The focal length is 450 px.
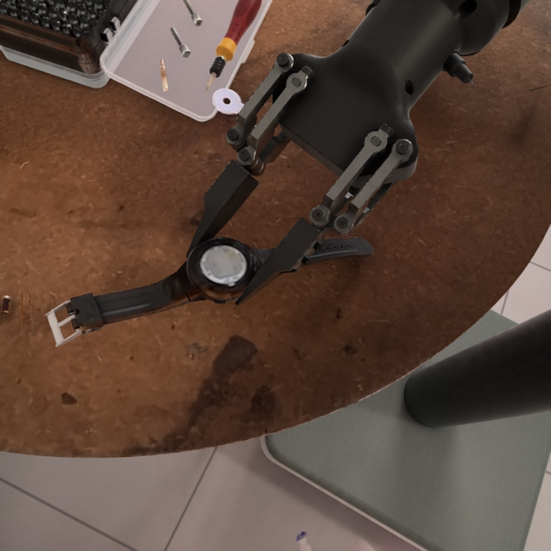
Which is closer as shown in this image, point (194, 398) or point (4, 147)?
point (194, 398)

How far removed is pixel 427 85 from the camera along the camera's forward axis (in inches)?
9.20

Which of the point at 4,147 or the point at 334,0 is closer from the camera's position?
the point at 4,147

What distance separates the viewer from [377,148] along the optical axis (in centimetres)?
22.1

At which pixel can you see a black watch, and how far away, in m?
[217,267], 0.249 m

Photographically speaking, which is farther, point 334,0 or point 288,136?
point 334,0

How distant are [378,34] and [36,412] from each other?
29.0 centimetres

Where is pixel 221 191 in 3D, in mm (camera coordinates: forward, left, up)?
(248, 30, 46)

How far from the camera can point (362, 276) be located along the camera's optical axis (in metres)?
0.33

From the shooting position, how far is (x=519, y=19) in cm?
45.2

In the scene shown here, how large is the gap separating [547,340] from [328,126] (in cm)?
46.9

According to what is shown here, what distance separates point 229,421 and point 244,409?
0.040ft

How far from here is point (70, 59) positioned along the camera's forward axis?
0.35 m

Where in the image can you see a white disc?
(234, 107)

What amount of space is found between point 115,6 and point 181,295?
0.845ft

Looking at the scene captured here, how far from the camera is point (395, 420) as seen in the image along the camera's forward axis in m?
1.00

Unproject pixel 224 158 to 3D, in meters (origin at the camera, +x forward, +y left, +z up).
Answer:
(0.363, 0.040, 0.094)

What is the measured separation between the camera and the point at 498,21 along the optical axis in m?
0.22

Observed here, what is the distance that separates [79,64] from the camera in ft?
1.16
